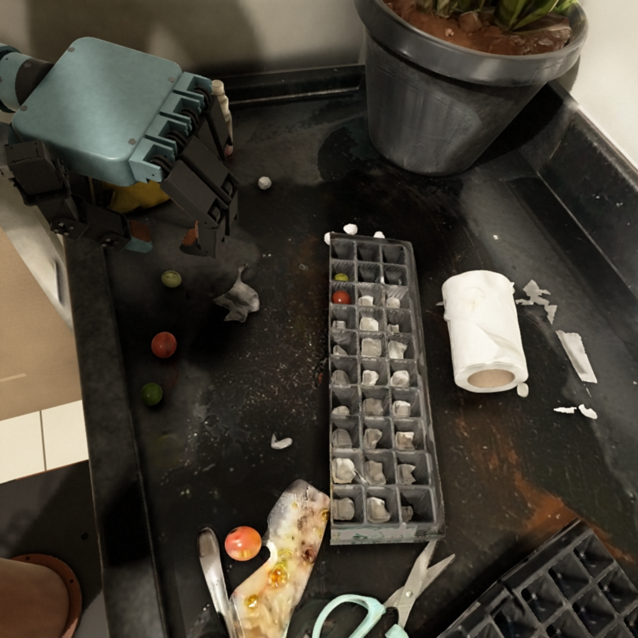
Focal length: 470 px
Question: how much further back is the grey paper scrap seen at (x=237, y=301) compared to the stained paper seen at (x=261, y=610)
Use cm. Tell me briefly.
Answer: 13 centimeters farther.

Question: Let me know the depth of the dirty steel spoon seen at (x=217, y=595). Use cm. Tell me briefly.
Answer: Approximately 34 centimeters.

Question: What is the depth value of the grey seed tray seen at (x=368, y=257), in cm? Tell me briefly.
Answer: Depth: 50 centimeters.

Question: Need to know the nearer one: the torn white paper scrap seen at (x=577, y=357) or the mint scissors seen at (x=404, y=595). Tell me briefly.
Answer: Closer: the mint scissors

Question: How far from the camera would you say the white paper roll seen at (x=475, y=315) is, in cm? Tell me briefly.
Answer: 43 centimeters from the camera.

